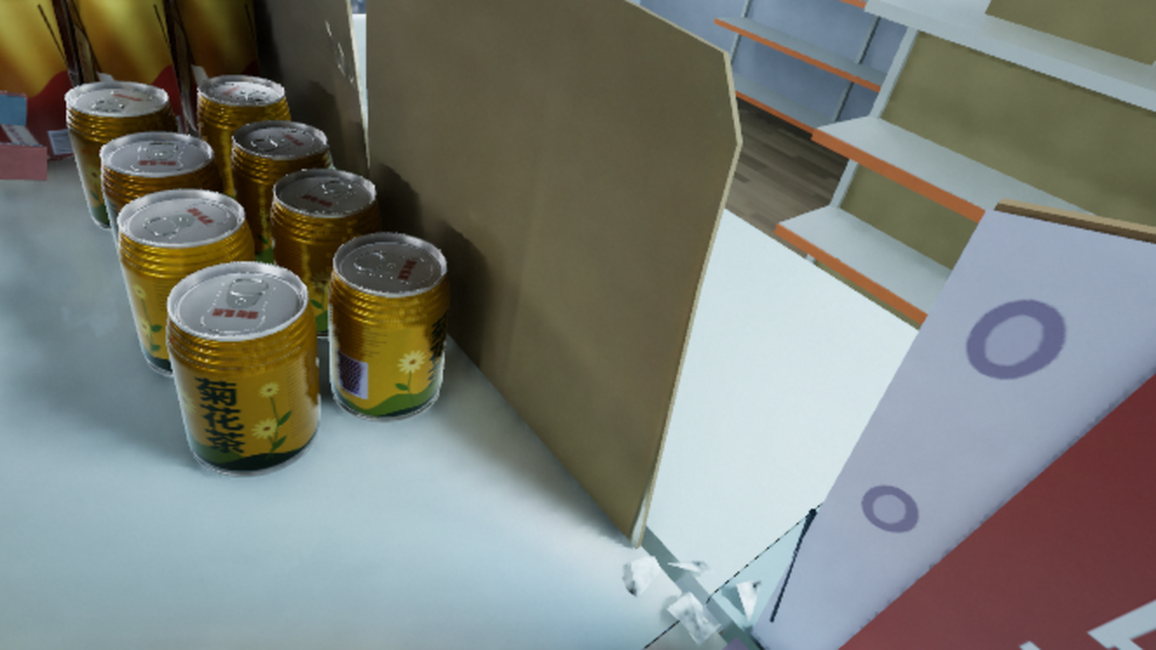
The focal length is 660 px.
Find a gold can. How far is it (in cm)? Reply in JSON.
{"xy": [236, 363], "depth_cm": 28.7}
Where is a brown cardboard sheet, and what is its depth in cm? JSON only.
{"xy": [532, 199], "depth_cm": 33.2}
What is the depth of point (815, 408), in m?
0.44
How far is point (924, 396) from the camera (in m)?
0.15
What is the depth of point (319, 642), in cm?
27.5
